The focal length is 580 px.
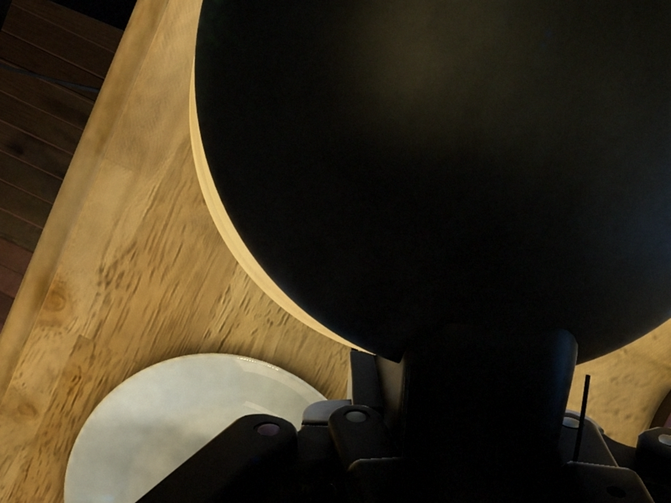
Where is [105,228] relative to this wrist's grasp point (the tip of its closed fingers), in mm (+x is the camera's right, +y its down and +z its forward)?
(-154, -51, 155)

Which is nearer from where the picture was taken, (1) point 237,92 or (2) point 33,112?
(1) point 237,92

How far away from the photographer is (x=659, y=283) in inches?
3.94

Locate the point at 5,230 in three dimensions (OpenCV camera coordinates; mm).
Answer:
(-714, -46, 1258)

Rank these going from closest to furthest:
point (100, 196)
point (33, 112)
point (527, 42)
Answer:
point (527, 42)
point (100, 196)
point (33, 112)

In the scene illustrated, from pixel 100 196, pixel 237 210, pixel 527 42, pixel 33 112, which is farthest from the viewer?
pixel 33 112

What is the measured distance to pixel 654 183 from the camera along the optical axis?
0.298 ft

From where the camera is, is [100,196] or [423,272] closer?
[423,272]

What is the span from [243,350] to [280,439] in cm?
22.1

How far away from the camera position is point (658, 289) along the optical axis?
0.101 metres

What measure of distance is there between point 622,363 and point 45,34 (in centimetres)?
127.8

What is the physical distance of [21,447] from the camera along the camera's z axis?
340mm

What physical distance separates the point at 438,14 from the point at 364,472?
73 mm

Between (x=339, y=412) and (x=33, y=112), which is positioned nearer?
(x=339, y=412)

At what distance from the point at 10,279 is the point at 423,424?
4.498 feet

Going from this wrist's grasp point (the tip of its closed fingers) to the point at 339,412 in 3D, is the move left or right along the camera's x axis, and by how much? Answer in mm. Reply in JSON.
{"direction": "left", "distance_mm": 25}

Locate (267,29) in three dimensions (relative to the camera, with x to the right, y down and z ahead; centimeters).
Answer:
(-1.1, -3.6, 9.3)

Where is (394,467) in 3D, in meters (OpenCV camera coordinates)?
(0.010, 0.036, 0.097)

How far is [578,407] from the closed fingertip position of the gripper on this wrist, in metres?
0.197

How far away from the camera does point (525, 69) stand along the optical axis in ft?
0.281

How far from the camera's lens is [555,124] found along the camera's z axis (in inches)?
3.42

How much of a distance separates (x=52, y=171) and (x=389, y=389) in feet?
4.231

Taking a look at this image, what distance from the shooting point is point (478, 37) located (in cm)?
8.5

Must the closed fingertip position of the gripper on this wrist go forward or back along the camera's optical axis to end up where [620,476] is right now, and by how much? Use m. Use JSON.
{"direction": "back", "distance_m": 0.072}

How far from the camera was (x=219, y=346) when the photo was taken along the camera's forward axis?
12.96 inches

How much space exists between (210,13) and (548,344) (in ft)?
0.270

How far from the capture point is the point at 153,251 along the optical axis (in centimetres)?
32.5
